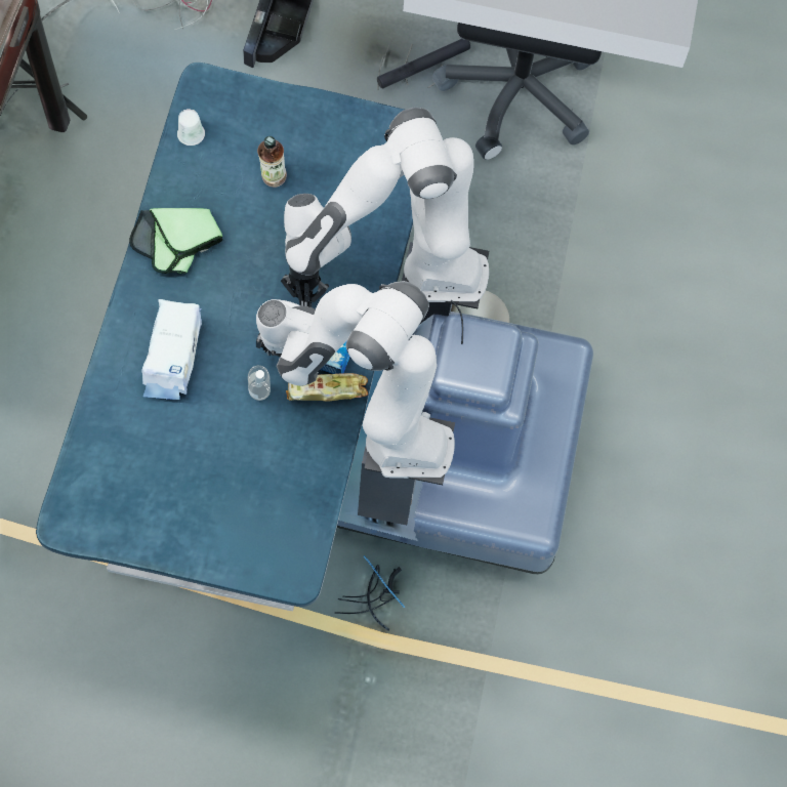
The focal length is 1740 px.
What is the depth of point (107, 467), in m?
4.382
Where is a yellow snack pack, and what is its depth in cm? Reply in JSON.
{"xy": [327, 382], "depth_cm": 443.8}
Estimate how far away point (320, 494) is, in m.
4.380
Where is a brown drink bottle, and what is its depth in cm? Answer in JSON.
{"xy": [273, 175], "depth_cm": 463.1}
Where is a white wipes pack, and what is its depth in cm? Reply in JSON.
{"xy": [167, 378], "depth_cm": 438.3}
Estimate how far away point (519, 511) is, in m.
4.849
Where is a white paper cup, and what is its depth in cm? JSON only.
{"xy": [196, 132], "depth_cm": 469.0}
